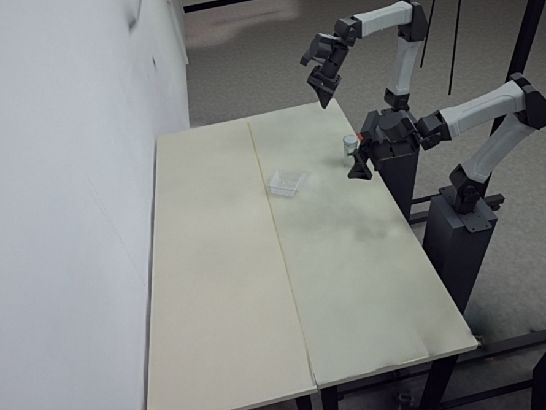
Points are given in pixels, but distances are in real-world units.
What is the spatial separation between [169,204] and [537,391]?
60.60 inches

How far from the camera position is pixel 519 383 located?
64.14 inches

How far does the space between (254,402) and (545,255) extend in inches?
69.58

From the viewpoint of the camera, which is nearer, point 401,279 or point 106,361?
point 106,361

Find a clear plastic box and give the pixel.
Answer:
[278, 183]

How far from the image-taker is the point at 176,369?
1059 millimetres

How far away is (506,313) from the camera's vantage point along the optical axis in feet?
6.07

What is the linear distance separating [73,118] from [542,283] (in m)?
2.07

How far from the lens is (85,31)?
1.22 m

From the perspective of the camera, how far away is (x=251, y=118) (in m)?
1.85

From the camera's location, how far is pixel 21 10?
843 millimetres

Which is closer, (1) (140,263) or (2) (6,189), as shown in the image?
(2) (6,189)

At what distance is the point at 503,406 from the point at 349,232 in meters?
0.99

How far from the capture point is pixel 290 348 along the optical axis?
1056 millimetres

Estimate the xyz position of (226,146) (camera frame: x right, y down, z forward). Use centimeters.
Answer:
(-19.7, -24.7, 172.2)

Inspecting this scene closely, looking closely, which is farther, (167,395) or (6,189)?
(167,395)

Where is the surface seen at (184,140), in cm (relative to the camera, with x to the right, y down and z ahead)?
(-38.7, -28.1, 179.1)

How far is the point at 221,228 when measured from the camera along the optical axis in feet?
4.56
